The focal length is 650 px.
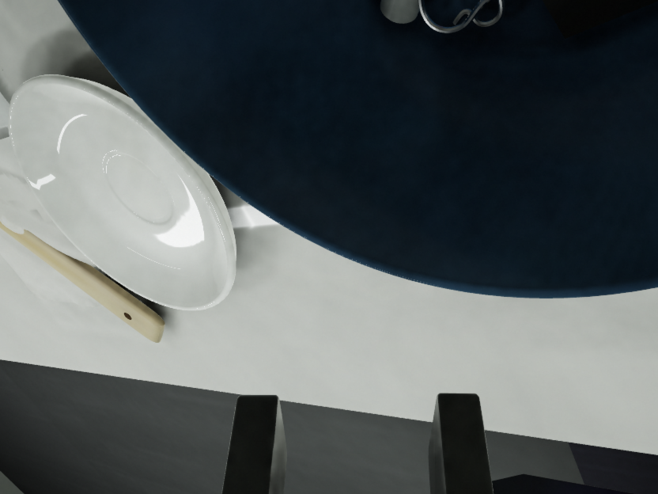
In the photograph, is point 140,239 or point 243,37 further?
point 140,239

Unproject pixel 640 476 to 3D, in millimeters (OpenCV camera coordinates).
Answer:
(787, 579, 1603)

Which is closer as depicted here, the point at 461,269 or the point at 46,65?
the point at 461,269

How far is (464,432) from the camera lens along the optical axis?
106mm

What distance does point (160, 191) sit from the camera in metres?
0.286

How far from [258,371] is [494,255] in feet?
0.791

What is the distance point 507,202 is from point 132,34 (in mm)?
94

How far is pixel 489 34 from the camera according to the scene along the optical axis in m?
0.164

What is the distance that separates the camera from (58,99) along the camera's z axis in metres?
0.269

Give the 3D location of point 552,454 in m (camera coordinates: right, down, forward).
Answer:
(0.606, 0.564, 1.735)

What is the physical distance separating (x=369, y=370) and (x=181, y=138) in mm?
174

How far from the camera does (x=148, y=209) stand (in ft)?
0.984

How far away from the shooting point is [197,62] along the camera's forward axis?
158mm

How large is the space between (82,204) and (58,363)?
0.819ft

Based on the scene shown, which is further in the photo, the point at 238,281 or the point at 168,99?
the point at 238,281

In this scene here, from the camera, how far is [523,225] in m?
0.136

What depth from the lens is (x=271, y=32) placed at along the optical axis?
0.164m
